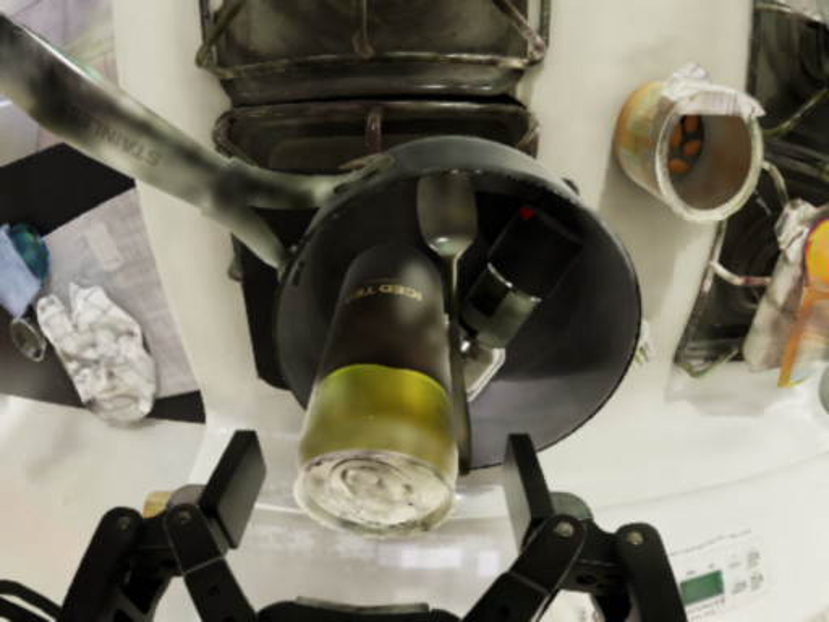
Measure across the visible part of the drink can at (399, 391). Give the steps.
True size: about 5.1 cm
Edges: (312, 387), (451, 394)
Size in the image = sqrt((451 - 312)^2 + (394 - 387)^2) = 139 px
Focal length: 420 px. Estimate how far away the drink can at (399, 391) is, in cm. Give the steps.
Distance = focal length * true size / size in the image = 420 * 5.1 / 139 = 15.4 cm
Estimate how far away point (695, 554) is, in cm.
23.1
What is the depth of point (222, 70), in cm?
22.2
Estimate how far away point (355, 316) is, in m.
0.172
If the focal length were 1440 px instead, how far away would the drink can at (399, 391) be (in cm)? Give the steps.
Distance = focal length * true size / size in the image = 1440 * 5.1 / 139 = 52.8 cm
